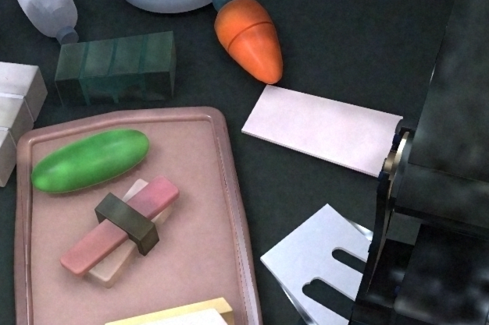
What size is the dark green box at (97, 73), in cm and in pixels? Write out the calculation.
Real span ~ 9.2 cm
Edges: (54, 78), (176, 64)
Span in pixels = sqrt((176 - 54)**2 + (78 - 64)**2) = 123 px
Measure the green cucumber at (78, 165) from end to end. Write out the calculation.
Real span ~ 8.5 cm
Edges: (32, 183), (148, 139)
Span in pixels = sqrt((148 - 32)**2 + (183 - 139)**2) = 124 px
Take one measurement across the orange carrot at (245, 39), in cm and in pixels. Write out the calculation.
Real span ~ 4.1 cm
Edges: (223, 45), (276, 32)
Span in pixels = sqrt((276 - 223)**2 + (45 - 32)**2) = 55 px
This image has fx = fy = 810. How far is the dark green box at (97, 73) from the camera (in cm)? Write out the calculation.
Depth = focal length * real span / span in pixels = 810 * 9.2 / 123 = 60.6 cm
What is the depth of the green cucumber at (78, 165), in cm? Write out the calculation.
Depth = focal length * real span / span in pixels = 810 * 8.5 / 124 = 55.5 cm
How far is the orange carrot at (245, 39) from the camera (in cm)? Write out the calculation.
Depth = focal length * real span / span in pixels = 810 * 4.1 / 55 = 60.4 cm
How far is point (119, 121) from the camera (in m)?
0.589
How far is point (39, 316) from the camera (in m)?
0.512
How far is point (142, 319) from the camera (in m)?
0.478
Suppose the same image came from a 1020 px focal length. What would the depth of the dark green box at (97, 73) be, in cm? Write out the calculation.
Depth = focal length * real span / span in pixels = 1020 * 9.2 / 123 = 76.3 cm
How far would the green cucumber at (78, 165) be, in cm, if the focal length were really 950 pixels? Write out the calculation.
Depth = focal length * real span / span in pixels = 950 * 8.5 / 124 = 65.1 cm
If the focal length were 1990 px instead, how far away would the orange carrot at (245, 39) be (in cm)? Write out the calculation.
Depth = focal length * real span / span in pixels = 1990 * 4.1 / 55 = 148.3 cm
